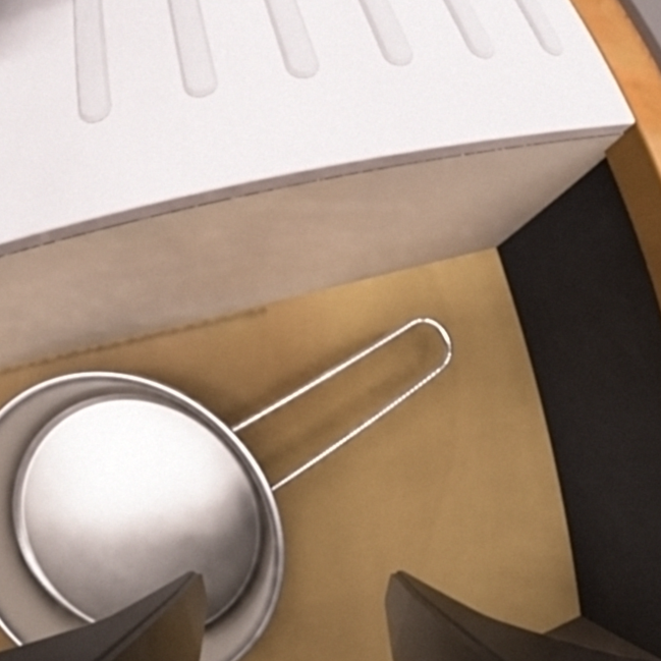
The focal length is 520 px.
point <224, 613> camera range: 0.156 m.
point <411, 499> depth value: 0.170 m.
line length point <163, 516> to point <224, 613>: 0.040 m.
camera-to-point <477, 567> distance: 0.169 m.
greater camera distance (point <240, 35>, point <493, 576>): Point <493, 576>.
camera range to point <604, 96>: 0.096 m.
